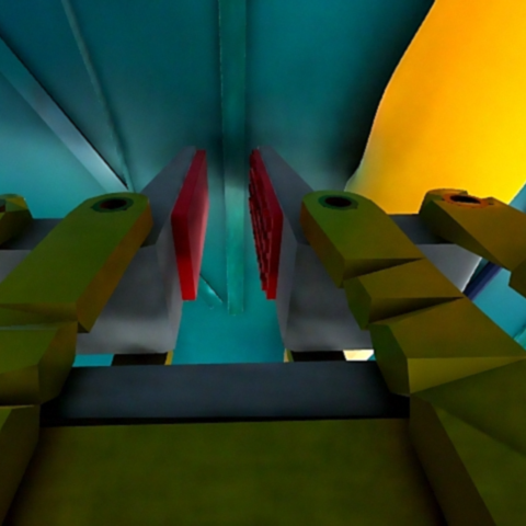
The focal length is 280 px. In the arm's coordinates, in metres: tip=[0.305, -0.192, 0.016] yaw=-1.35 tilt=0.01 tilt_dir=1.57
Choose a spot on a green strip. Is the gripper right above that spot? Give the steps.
Green strip: pixel (236, 186)
Where the gripper would land: (228, 172)
Gap right in the image ≈ 0.004 m
Gap up in the image ≈ -0.006 m
Image right, in the arm's axes = (cos(yaw), sin(yaw)) = (cos(-1.35), sin(-1.35)) = (0.219, -0.976)
Image up, in the arm's axes = (-sin(yaw), cos(yaw)) = (0.976, 0.219)
Move = gap right × image right + gap up × image up = 0.004 × (0.219, -0.976) + (-0.006) × (0.976, 0.219) = (-0.005, -0.005) m
New position = tip + move = (0.305, -0.192) + (-0.005, -0.005) = (0.300, -0.197) m
Distance to move = √((-0.005)² + (-0.005)²) = 0.007 m
Lined up (within 0.02 m)? 0.007 < 0.02, so yes
